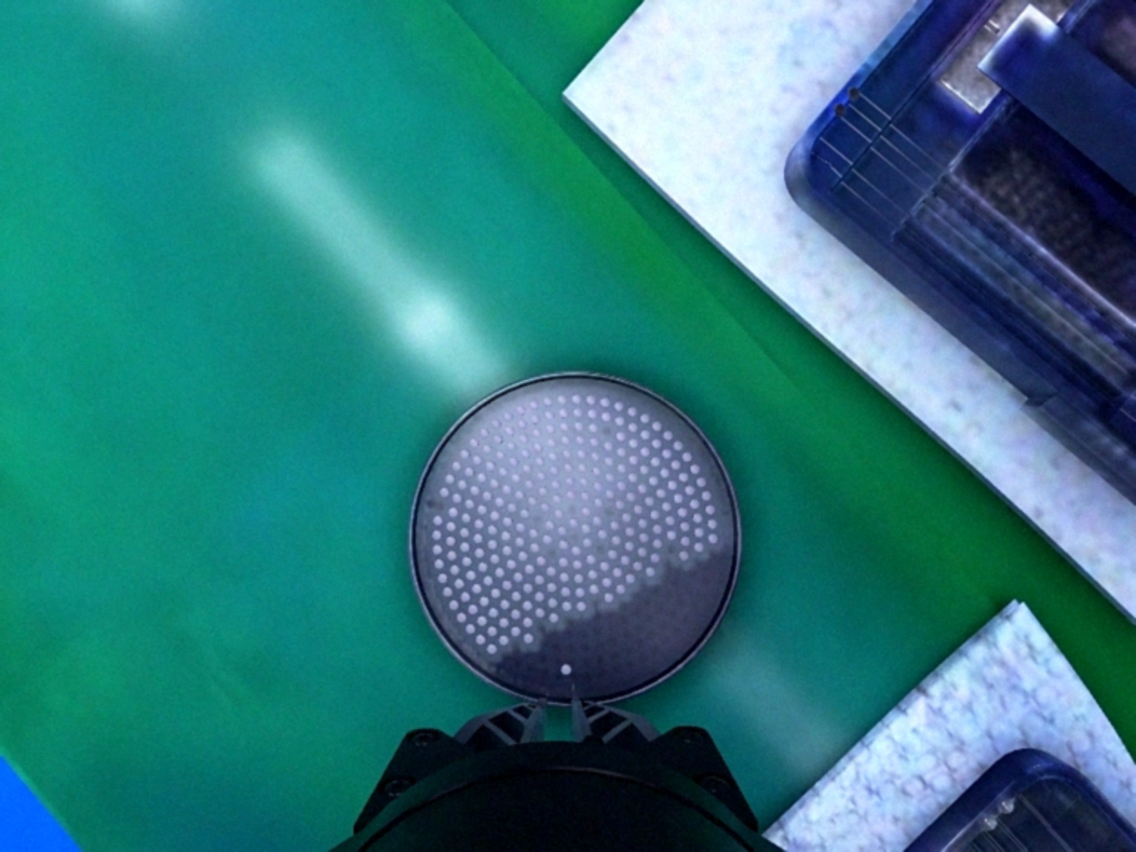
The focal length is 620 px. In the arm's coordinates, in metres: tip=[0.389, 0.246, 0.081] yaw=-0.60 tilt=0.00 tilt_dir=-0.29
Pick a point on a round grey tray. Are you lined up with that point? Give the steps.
Round grey tray: at (503, 561)
Where the gripper would land: (559, 671)
Error right in the picture ~ -0.018 m
Error up in the picture ~ 0.033 m
Picture right, in the arm's axes = (cos(yaw), sin(yaw)) = (cos(-0.60), sin(-0.60)) = (0.825, -0.565)
Picture up, in the arm's axes = (-sin(yaw), cos(yaw)) = (0.565, 0.825)
Move = error right * picture right + error up * picture up = -0.018 * (0.825, -0.565) + 0.033 * (0.565, 0.825) = (0.004, 0.037) m
Target = tip + move = (0.389, 0.246) + (0.004, 0.037) = (0.393, 0.283) m
Length of the move = sqrt(0.004**2 + 0.037**2) = 0.037 m
Lined up (within 0.02 m)? 0.037 >= 0.02, so no
